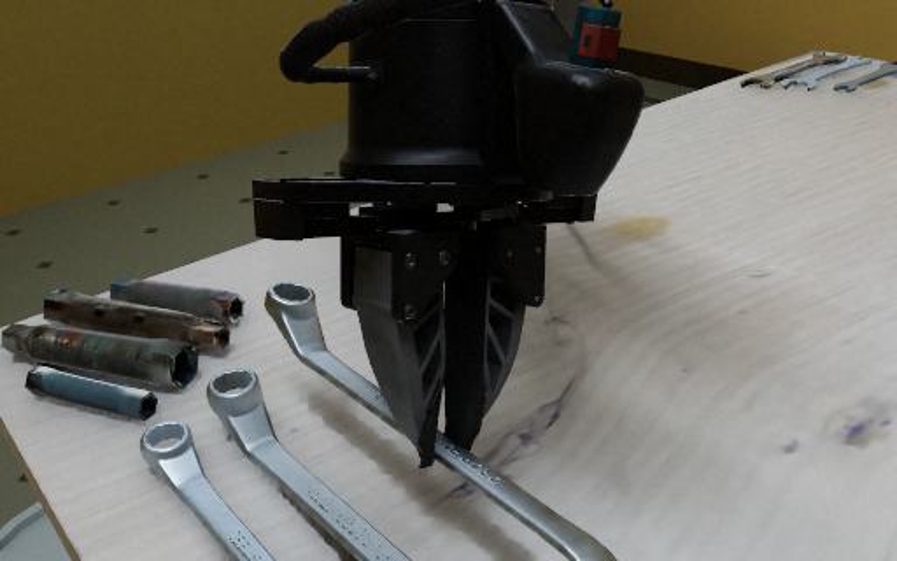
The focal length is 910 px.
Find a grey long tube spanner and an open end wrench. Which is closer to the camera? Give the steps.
Grey long tube spanner: pixel (77, 344), depth ~ 48.8 cm
Open end wrench: pixel (815, 78), depth ~ 88.8 cm
Comparison: 48.8 < 88.8
Answer: grey long tube spanner
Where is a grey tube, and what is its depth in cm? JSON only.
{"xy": [62, 391], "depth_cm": 46.6}
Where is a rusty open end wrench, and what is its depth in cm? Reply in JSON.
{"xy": [785, 72], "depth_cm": 90.7}
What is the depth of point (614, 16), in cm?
26.9
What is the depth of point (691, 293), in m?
0.535
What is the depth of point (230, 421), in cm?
42.2
